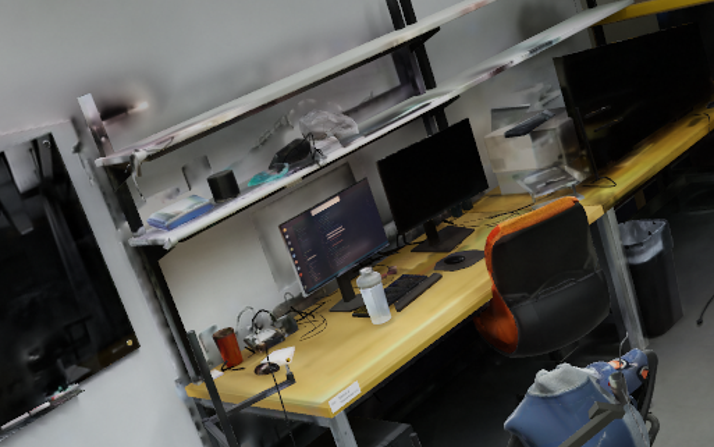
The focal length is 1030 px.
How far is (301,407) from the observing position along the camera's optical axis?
3643 millimetres

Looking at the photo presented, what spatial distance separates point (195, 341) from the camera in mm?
2479

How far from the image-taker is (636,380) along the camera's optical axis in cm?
270.8

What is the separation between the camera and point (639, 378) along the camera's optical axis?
2718 millimetres

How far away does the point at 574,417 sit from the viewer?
2.546 metres

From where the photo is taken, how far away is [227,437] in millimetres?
2533

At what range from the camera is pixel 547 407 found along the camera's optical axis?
8.497 ft

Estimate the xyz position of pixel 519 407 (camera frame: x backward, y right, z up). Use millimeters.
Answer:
(-2651, 422, -476)

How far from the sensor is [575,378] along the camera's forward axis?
100.76 inches

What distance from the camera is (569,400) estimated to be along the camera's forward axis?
100.52 inches
